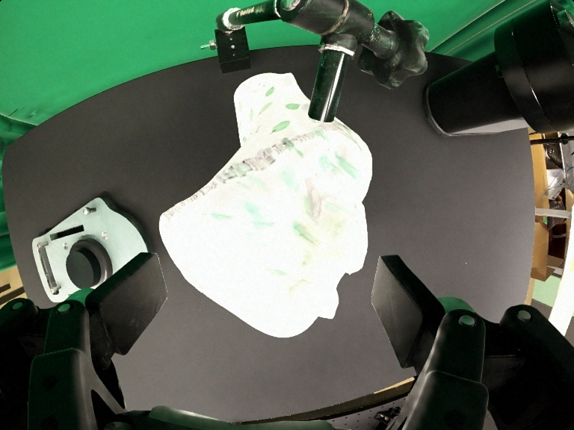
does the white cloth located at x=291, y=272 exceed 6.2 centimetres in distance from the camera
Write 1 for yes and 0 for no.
1
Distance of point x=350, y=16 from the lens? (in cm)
Approx. 12 centimetres.
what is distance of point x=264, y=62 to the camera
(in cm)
Approx. 33 centimetres.
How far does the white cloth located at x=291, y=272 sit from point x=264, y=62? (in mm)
Approx. 328 millimetres.
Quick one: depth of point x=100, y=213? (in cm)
Approx. 30 centimetres.
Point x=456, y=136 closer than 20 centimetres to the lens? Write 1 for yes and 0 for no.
0
